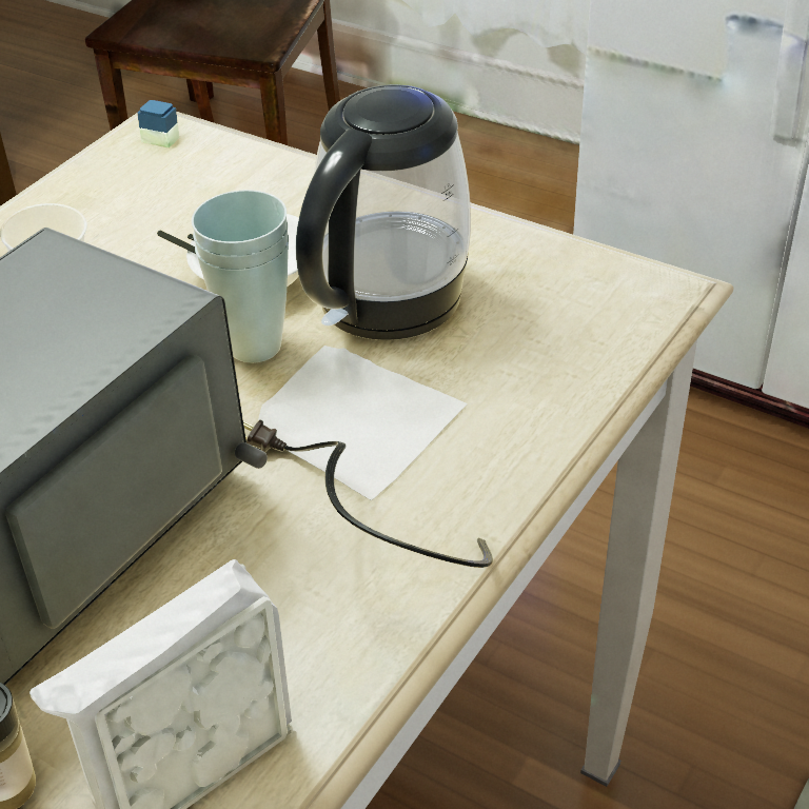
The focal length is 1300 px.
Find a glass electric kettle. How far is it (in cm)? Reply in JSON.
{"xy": [396, 256], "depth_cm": 122.7}
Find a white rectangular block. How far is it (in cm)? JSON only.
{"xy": [193, 747], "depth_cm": 90.5}
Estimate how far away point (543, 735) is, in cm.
197.5
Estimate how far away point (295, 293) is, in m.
1.378
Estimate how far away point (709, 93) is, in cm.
205.6
